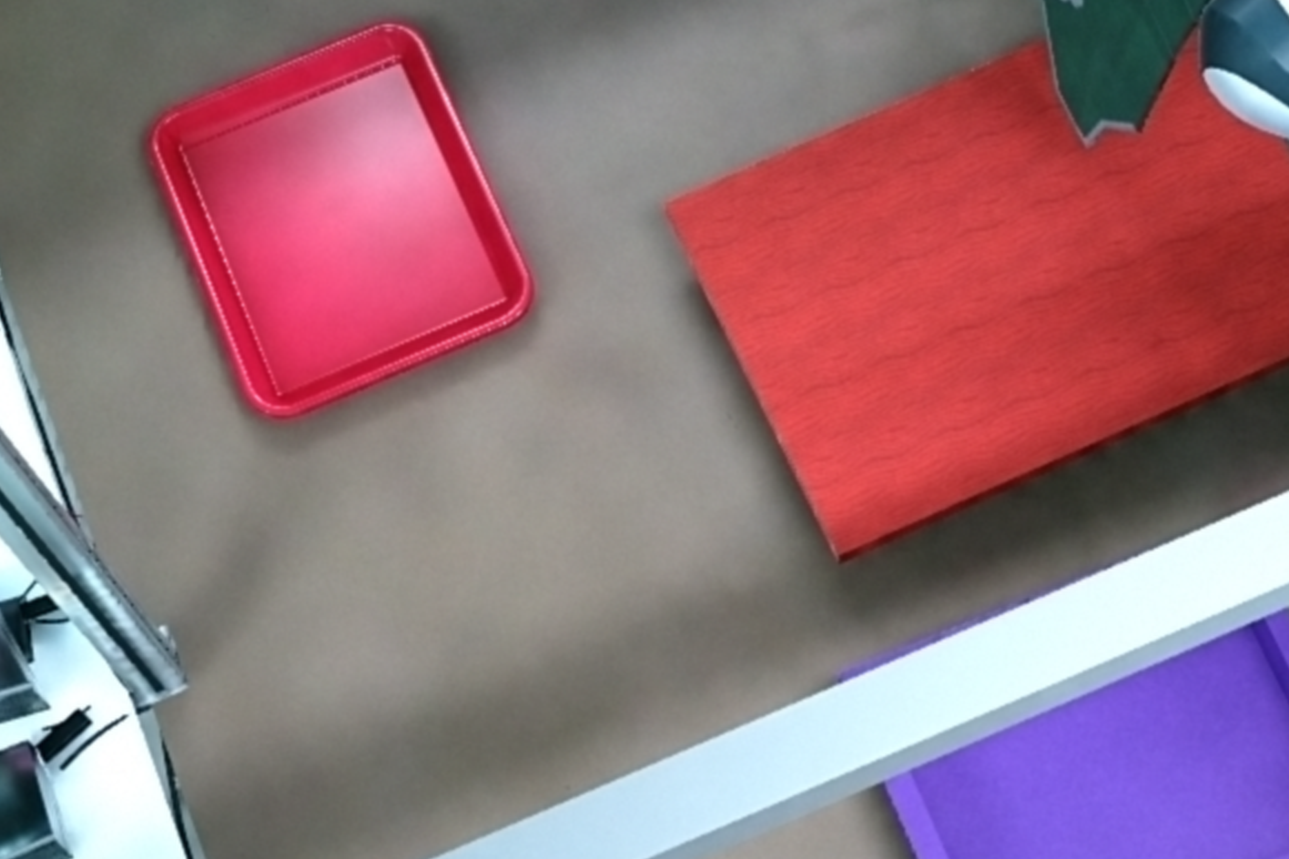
Is the red tray at column 347, row 227's width bigger than 0.19 m? (yes/no)
yes
Can you tell how far the board at column 1010, row 336 is from the camera, in meters?
about 2.35 m
How far is the red tray at column 347, row 227 from me, looking through this camera, in meters?
about 2.54 m
What's the straight distance from the board at column 1010, row 336 over to the red tray at column 347, row 227, in meters?
about 0.61 m
